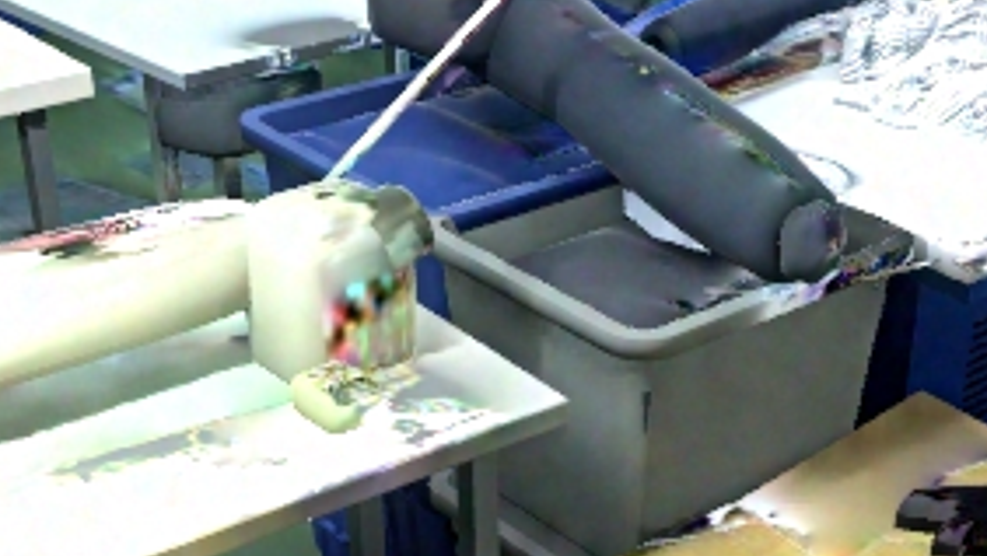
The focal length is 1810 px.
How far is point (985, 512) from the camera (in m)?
2.43
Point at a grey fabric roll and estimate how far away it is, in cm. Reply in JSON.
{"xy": [663, 162], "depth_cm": 236.6}
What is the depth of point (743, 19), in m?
2.90
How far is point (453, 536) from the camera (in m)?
2.69
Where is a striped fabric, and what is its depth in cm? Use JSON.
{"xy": [967, 127], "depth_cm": 283.8}
